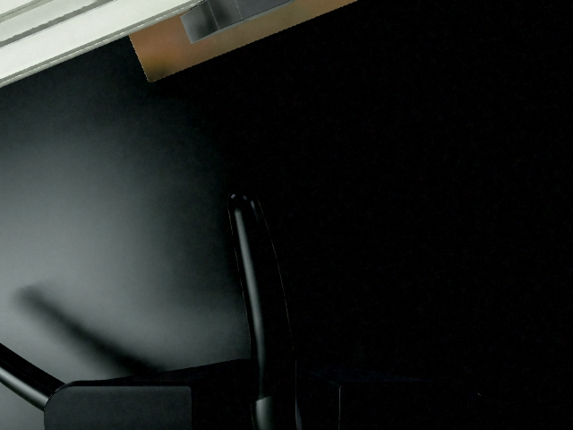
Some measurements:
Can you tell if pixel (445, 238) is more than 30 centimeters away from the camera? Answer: Nope
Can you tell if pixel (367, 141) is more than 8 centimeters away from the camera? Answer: Yep
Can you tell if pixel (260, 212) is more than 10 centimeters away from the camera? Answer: Yep
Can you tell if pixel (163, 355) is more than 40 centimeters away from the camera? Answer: Nope
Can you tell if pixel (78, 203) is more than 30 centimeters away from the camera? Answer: Nope
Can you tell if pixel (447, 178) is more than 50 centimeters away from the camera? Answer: Nope
